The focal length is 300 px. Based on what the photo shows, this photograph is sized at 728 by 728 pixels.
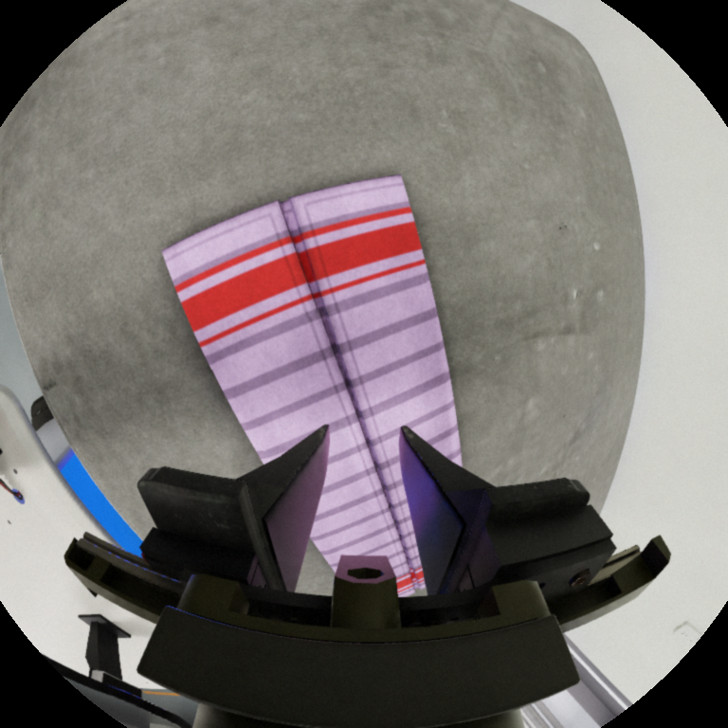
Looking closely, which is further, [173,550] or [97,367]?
[97,367]

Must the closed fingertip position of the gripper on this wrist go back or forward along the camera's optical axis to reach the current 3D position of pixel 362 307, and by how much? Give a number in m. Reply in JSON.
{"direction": "forward", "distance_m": 0.060}

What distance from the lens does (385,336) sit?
0.202 m

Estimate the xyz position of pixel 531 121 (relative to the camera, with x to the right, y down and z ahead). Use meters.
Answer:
(0.168, -0.244, 0.197)

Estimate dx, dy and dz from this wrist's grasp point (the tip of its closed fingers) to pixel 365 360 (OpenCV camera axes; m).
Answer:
(0.001, -0.035, 0.071)

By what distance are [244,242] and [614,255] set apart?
43.8cm

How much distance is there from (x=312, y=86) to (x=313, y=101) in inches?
0.57

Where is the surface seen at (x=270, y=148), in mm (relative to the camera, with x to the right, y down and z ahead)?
(-59, -137, 150)

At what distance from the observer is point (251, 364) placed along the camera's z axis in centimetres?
17.8

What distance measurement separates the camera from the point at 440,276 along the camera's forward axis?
21.2 centimetres

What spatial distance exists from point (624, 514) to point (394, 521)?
69.9 centimetres

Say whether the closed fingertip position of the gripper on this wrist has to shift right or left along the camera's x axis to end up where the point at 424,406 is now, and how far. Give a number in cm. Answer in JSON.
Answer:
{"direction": "right", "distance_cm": 4.7}

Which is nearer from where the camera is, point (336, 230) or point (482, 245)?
point (336, 230)

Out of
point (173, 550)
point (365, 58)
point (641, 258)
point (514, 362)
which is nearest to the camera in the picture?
point (173, 550)

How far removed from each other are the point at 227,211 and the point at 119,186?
8.3cm

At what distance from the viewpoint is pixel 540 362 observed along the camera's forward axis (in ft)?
0.908

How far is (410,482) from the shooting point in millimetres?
103

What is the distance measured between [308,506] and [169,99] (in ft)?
0.830

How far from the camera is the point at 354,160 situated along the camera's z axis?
169mm

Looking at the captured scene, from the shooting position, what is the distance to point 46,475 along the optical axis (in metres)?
0.144

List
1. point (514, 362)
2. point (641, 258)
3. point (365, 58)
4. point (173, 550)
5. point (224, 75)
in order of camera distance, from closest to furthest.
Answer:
1. point (173, 550)
2. point (224, 75)
3. point (365, 58)
4. point (514, 362)
5. point (641, 258)

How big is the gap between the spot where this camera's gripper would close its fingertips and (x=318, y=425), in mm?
81

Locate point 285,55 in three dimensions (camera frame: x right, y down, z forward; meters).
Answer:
(-0.056, -0.220, 0.126)

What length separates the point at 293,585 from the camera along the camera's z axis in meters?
0.076

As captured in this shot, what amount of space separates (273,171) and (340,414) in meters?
0.170

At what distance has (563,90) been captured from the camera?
0.643 ft

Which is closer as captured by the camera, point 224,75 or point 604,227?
point 224,75
